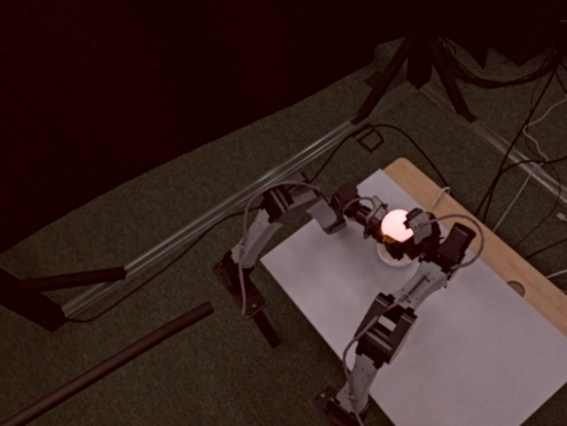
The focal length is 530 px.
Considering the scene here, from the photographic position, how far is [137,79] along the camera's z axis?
222.9cm

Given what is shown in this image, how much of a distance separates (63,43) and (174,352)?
1.280 metres

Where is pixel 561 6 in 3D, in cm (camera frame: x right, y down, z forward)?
(126.5, -93.8, 241.1)

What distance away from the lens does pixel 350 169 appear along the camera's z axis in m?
2.497

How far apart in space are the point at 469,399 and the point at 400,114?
1571 millimetres

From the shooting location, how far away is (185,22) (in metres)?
2.111

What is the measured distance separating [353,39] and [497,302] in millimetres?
1579

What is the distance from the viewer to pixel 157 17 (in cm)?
203.0

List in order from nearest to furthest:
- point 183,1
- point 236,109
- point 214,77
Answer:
point 183,1 < point 214,77 < point 236,109

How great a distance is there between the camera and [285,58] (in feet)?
8.046

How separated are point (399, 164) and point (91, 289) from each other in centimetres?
146.0

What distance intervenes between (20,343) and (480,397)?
192.9 centimetres

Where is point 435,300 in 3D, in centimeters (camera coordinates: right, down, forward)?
(43.1, 24.8, 150.2)

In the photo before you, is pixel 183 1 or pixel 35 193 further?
pixel 35 193

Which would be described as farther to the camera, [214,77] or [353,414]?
[214,77]

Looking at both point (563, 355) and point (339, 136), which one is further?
point (339, 136)

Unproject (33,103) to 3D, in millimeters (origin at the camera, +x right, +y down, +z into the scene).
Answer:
(-976, -427, 2066)

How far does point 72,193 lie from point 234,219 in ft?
2.624

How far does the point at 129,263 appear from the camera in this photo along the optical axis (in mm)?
2388

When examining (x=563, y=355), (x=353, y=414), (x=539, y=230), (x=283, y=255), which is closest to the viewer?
(x=353, y=414)

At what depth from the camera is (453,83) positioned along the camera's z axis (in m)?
2.433

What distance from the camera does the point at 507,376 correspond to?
1.375m

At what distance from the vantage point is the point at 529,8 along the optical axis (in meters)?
2.345
